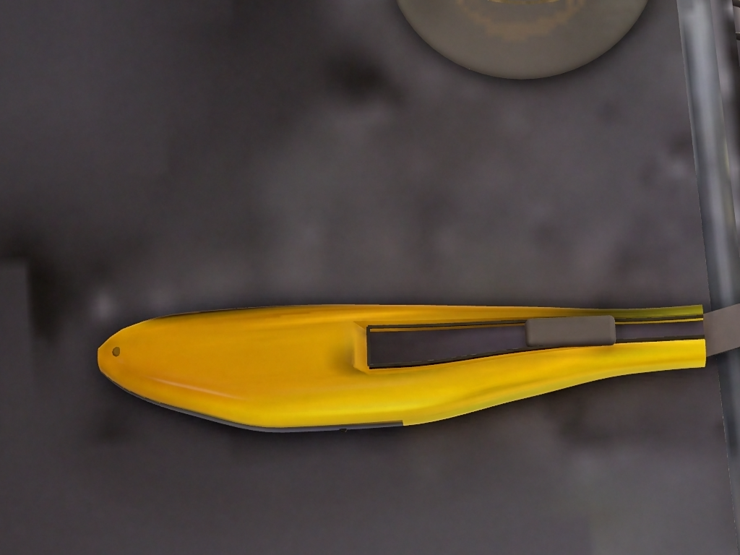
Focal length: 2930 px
### what depth is the spot at pixel (26, 143) at
In millimetres, please.
615 mm.

### how far is the spot at pixel (352, 139) from the yellow utility knife near (184, 359) in real life
In millimetres, please.
61 mm.

### Quick one: depth of the yellow utility knife near (184, 359)? In millimetres, please.
587 mm.

### What's the distance between the spot at pixel (539, 243) and the spot at pixel (465, 433)? In millimetres, please.
43 mm.

### Tell me the distance from the viewpoint to the spot at pixel (141, 73). In millimetres, please.
617 mm.

### How much distance separates the camera from the spot at pixel (539, 243)? In millimetres, please.
605 mm.

